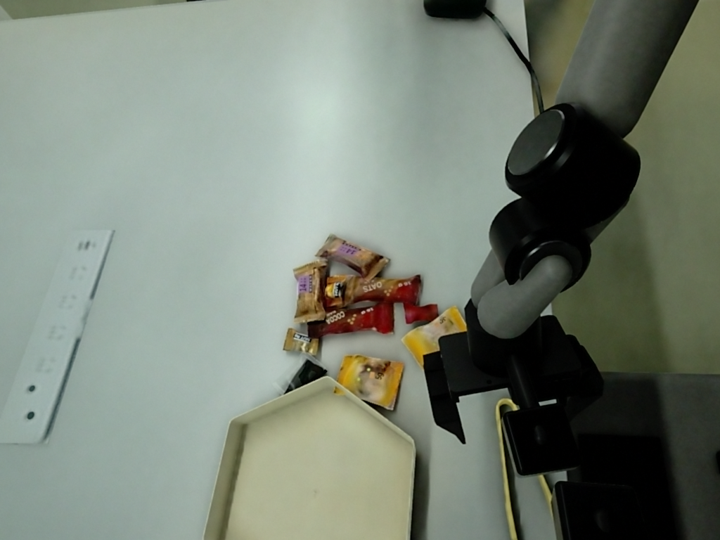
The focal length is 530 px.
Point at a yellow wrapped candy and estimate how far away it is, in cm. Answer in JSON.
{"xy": [380, 386], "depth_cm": 56.2}
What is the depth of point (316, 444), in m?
0.568
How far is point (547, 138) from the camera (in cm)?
32.0
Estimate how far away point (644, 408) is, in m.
1.055
